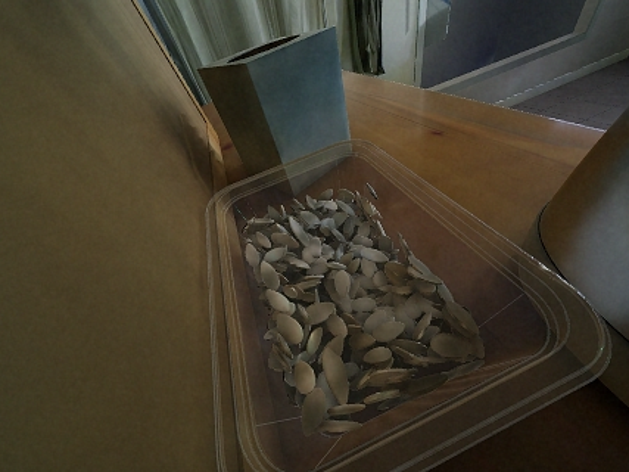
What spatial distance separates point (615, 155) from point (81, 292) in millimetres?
184

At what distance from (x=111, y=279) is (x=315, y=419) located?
0.096m

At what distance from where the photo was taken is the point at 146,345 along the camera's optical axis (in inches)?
3.02

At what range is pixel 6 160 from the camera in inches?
2.48

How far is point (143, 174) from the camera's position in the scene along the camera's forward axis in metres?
0.129

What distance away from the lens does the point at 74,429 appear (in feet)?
0.162

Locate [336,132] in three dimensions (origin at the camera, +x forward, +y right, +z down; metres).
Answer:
(0.288, 0.027, -0.126)

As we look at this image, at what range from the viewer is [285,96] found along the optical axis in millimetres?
226

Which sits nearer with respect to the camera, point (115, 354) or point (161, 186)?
point (115, 354)

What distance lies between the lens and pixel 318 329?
0.129m

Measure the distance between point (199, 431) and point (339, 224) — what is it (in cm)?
14.6

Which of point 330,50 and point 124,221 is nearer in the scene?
point 124,221

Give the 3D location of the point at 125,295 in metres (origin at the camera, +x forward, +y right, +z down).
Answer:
(0.079, -0.062, 0.020)

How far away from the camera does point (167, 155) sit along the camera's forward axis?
0.176m

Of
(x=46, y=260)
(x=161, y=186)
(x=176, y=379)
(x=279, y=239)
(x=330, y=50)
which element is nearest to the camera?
(x=46, y=260)

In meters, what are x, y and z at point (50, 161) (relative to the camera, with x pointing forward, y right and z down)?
(0.076, -0.084, -0.024)

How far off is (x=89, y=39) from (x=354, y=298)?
0.750 feet

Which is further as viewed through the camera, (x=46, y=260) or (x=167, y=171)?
(x=167, y=171)

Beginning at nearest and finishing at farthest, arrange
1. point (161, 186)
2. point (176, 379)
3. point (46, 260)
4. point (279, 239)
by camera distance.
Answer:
point (46, 260) → point (176, 379) → point (161, 186) → point (279, 239)

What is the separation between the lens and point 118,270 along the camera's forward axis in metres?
0.081

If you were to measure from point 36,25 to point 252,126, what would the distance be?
0.159m

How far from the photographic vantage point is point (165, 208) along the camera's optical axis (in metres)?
0.134

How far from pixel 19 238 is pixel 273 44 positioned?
1.145 ft
